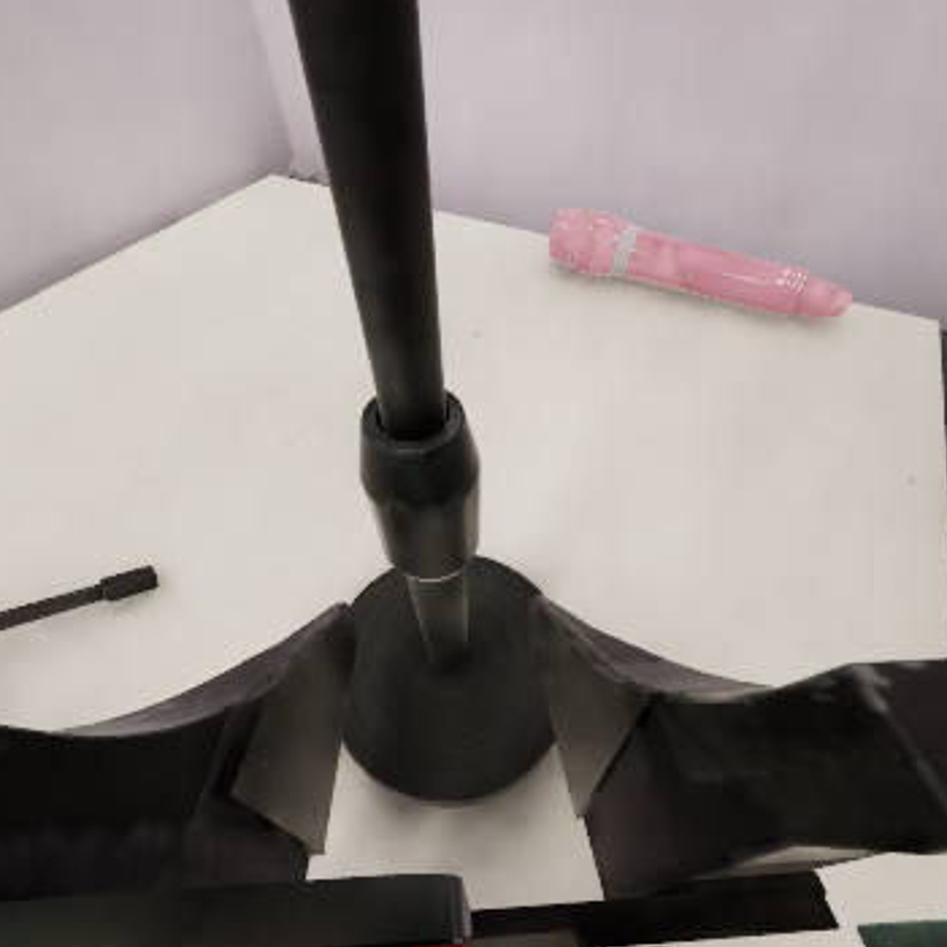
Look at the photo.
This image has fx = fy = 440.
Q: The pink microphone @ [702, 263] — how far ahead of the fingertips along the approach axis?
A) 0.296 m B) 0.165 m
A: A
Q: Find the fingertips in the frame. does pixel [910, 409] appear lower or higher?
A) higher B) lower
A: A
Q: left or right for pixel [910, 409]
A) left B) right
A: B
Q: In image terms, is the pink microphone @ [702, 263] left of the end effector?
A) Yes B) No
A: B
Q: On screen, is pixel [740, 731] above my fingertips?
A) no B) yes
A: A
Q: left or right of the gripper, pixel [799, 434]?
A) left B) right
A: B
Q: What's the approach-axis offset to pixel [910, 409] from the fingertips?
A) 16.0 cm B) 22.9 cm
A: A
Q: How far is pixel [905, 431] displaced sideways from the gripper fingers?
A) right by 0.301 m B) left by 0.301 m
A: A
